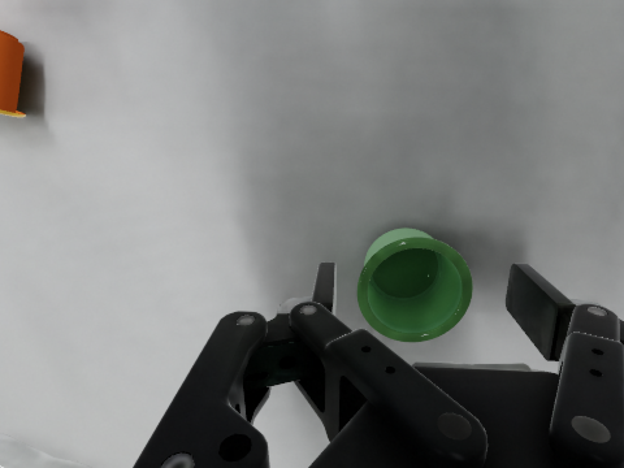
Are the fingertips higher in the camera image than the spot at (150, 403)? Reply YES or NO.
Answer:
YES.
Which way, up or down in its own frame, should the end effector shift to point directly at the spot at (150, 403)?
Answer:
Down.
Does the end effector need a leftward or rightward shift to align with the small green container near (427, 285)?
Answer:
Right.
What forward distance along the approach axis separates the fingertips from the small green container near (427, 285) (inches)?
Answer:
~1.4 in.
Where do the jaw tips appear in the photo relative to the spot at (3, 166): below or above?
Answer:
Below.
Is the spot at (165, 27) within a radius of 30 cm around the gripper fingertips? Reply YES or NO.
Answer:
YES.
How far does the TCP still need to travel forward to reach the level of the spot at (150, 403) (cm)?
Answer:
~3.7 cm.
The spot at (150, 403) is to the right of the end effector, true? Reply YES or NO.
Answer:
NO.
